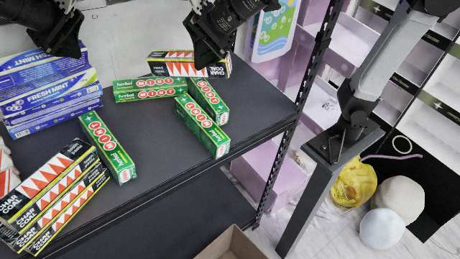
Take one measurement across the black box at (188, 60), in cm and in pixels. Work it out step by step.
Physical size ≈ 6.0 cm
Edges: (188, 77), (189, 49)
Size in pixels = √((189 - 188)² + (77 - 49)²) = 28 px
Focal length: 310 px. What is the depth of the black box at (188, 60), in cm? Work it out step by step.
Distance from the camera = focal length × physical size / size in pixels = 310 × 6.0 / 28 = 66.4 cm
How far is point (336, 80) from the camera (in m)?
1.698
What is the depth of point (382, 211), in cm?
123.3
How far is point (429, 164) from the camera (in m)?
1.372
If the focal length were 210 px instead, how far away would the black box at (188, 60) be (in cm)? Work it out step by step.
Distance from the camera = focal length × physical size / size in pixels = 210 × 6.0 / 28 = 45.0 cm
